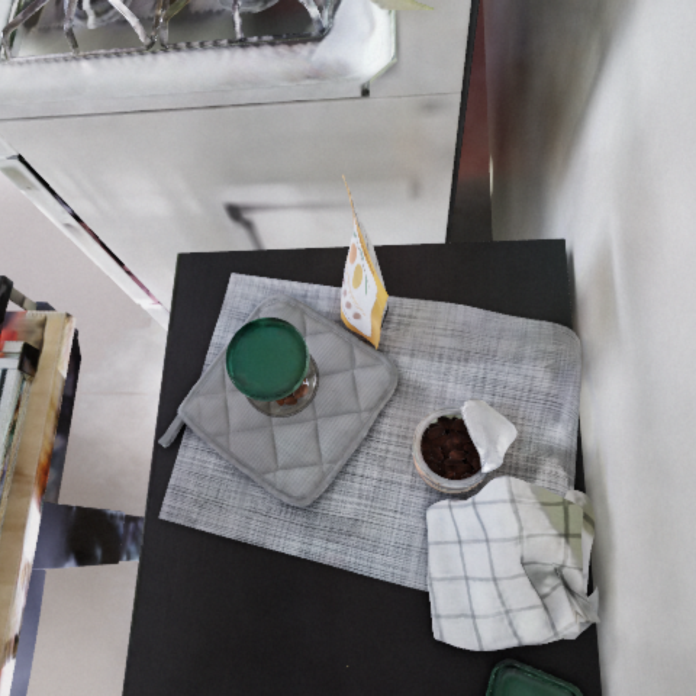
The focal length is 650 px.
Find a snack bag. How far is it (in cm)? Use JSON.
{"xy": [364, 305], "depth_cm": 69.6}
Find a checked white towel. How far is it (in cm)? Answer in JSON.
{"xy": [502, 570], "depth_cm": 62.9}
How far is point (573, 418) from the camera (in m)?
0.704
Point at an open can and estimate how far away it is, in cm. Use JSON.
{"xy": [483, 421], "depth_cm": 66.7}
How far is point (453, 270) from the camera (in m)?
0.804
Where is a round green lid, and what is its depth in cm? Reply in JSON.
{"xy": [263, 361], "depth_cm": 68.7}
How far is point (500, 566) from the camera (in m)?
0.630
